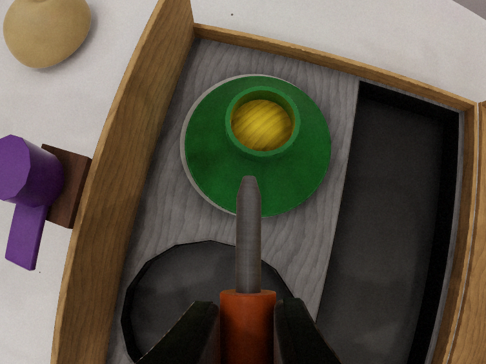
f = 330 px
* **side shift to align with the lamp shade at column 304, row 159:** right by 2 centimeters
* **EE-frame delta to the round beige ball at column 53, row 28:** left by 14 centimeters; up by 11 centimeters; forward by 12 centimeters
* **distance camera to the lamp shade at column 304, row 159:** 16 centimeters
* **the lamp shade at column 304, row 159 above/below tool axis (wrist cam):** up by 3 centimeters
